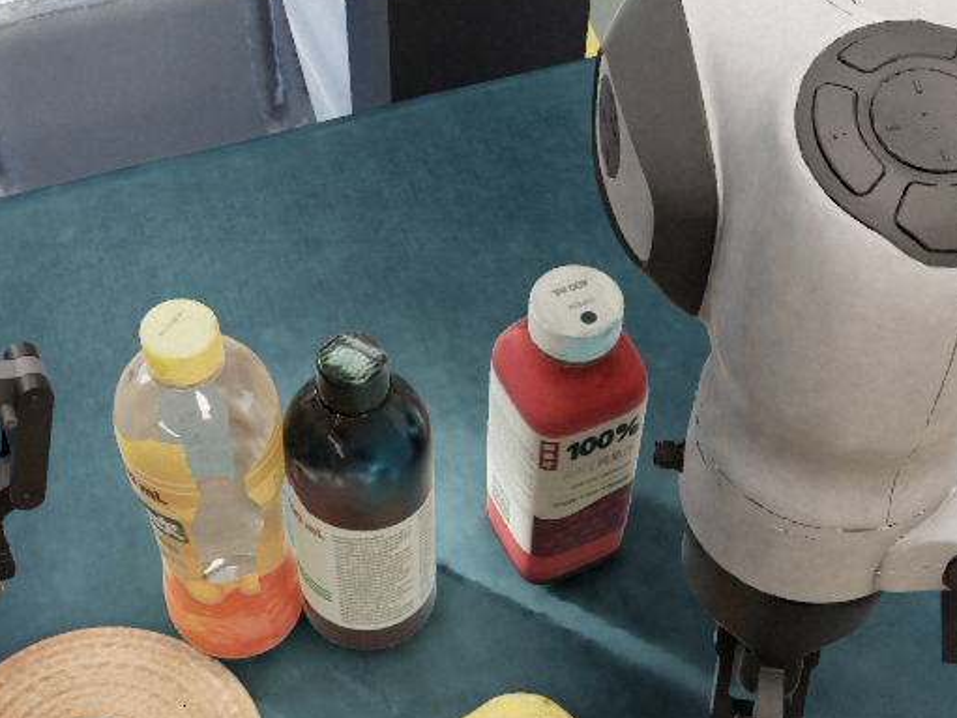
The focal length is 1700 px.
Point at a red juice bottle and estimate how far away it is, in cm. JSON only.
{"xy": [587, 407], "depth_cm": 73.7}
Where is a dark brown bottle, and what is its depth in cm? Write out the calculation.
Location: (347, 525)
Edges: (290, 514), (434, 507)
Span in pixels = sqrt((434 - 290)^2 + (514 - 507)^2) = 144 px
Actual span: about 6.3 cm
Depth = focal length * actual span / span in pixels = 1700 * 6.3 / 144 = 74.4 cm
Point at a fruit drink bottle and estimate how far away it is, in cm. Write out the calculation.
Location: (190, 452)
Edges: (148, 513), (282, 485)
Span in pixels = sqrt((282 - 148)^2 + (513 - 485)^2) = 137 px
Actual span: about 5.8 cm
Depth = focal length * actual span / span in pixels = 1700 * 5.8 / 137 = 72.0 cm
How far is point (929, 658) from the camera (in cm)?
84.6
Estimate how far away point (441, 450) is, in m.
0.898
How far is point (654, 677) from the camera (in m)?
0.832
